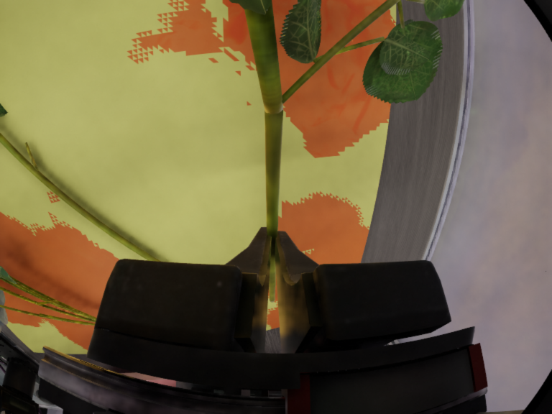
depth reading for the rose stem @ (123, 239)	185 millimeters
distance from pixel (257, 88) to pixel (142, 172)	105 millimeters
closest between pixel (390, 256) and pixel (234, 211)	pixel (234, 211)
farther target (pixel (422, 402), pixel (282, 64))	pixel (282, 64)
pixel (257, 88) depth	167 millimeters
estimated depth of pixel (142, 172)	172 millimeters
